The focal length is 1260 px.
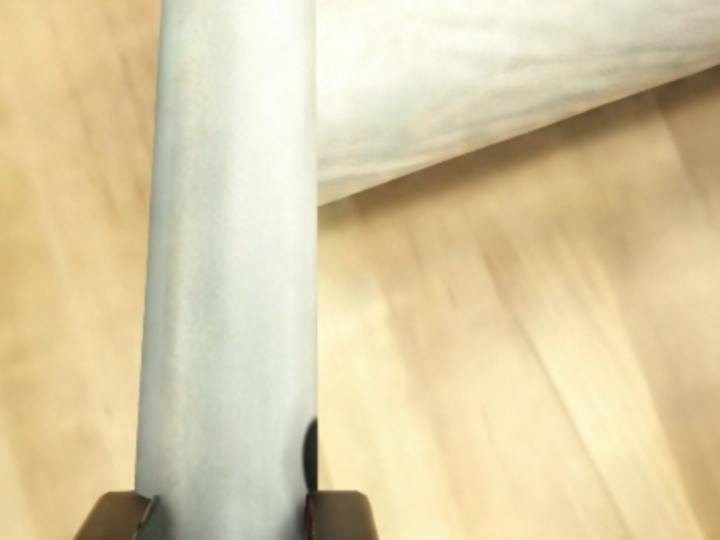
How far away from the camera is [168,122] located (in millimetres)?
150

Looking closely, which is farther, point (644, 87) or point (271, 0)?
point (644, 87)

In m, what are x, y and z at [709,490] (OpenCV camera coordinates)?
(0.081, 0.052, 0.301)

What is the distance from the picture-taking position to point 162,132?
0.494 ft

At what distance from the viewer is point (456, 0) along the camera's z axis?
10.55 inches

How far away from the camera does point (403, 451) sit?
0.31 m

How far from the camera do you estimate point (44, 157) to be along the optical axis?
12.99 inches

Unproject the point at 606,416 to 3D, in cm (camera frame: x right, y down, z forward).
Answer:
(5.9, 3.5, 30.6)

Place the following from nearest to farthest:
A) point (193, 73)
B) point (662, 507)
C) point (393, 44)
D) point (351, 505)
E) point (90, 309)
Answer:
point (351, 505) < point (193, 73) < point (393, 44) < point (662, 507) < point (90, 309)

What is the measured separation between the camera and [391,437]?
0.31 metres

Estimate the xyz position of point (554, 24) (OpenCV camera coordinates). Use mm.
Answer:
(41, -52, 268)

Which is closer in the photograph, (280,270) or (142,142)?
(280,270)

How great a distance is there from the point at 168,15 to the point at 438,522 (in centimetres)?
18.2

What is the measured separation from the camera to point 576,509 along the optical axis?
0.30 meters

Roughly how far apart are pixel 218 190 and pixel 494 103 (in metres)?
0.14

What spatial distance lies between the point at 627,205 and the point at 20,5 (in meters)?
0.17

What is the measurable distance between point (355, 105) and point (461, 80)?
0.077ft

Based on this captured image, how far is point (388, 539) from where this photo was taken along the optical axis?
1.011ft

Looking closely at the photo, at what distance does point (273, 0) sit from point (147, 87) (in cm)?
17.9

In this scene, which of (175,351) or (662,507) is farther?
(662,507)

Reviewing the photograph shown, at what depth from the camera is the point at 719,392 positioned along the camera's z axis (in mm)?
304

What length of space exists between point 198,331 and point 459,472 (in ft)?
0.59

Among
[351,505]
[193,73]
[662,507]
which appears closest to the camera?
[351,505]
